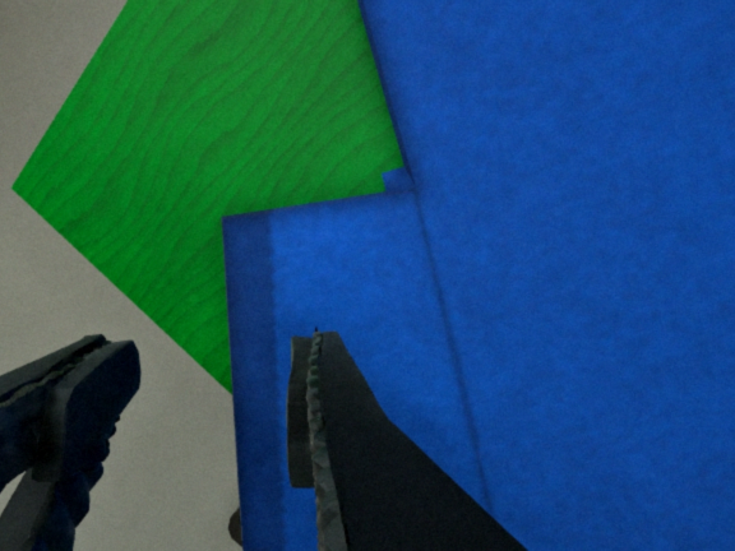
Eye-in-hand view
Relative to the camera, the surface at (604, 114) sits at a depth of 102 millimetres.
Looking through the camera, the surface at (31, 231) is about 230 millimetres away.
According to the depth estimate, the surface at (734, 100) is 100 millimetres from the camera.
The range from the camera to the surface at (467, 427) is 112 millimetres.
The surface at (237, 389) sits 116 millimetres from the camera.
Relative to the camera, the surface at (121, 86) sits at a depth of 114 millimetres.
